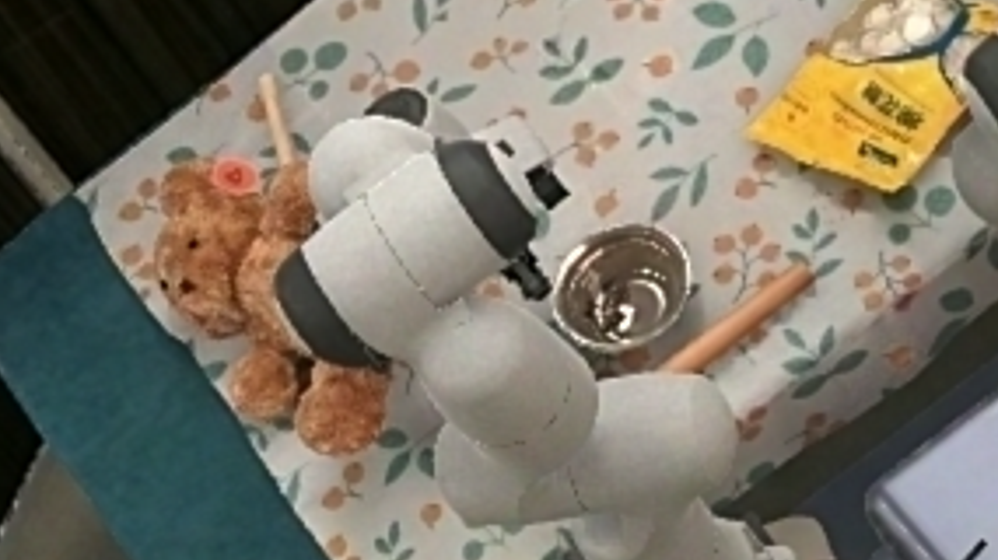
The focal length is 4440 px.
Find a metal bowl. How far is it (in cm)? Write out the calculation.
Position in the image: (579, 274)
Endpoints: (569, 339), (672, 236)
Apparent size = √((672 - 569)² + (339 - 236)²) = 146 px
True size ≈ 13.5 cm
Distance = focal length · true size / apparent size = 4440 · 13.5 / 146 = 410.5 cm
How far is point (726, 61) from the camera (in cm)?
423.8
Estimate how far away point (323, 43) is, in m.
4.469
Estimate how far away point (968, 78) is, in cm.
332.2
